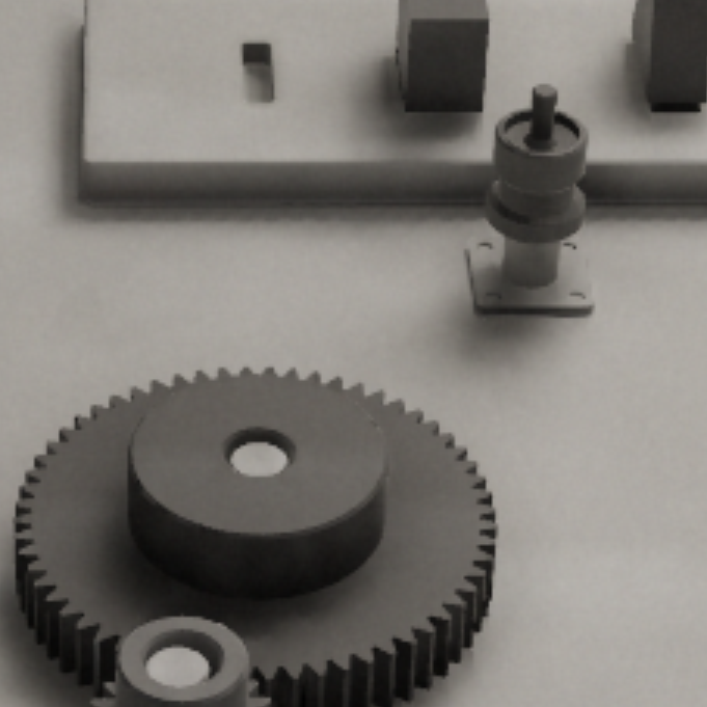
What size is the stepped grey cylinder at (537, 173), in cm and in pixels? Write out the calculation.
Physical span ≈ 2.3 cm
Edge pixels: (534, 242), (541, 84)
Span in the image = √((541 − 534)² + (242 − 84)²) = 158 px
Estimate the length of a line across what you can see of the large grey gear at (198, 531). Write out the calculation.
Physical span ≈ 6.3 cm
Edge pixels: (18, 494), (491, 593)
Span in the image = √((491 − 18)² + (593 − 494)²) = 483 px
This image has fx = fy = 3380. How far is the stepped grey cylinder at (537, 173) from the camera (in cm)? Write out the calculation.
Distance from the camera = focal length × physical span / span in the image = 3380 × 2.3 / 158 = 49.2 cm
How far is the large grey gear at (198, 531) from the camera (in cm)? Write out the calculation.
Distance from the camera = focal length × physical span / span in the image = 3380 × 6.3 / 483 = 44.1 cm
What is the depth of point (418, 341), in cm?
48.7
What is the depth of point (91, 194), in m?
0.509
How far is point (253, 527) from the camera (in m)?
0.420
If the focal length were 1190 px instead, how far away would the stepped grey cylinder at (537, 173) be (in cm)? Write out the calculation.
Distance from the camera = focal length × physical span / span in the image = 1190 × 2.3 / 158 = 17.3 cm
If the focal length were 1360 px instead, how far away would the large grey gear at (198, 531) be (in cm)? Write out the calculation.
Distance from the camera = focal length × physical span / span in the image = 1360 × 6.3 / 483 = 17.7 cm
